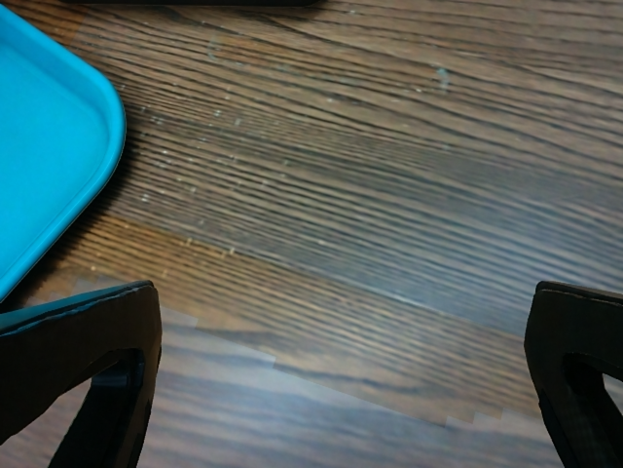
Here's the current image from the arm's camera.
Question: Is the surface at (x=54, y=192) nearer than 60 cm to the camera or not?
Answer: Yes.

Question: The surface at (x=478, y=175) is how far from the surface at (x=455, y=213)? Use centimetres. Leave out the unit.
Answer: 2.2

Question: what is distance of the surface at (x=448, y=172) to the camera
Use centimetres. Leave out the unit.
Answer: 23.7

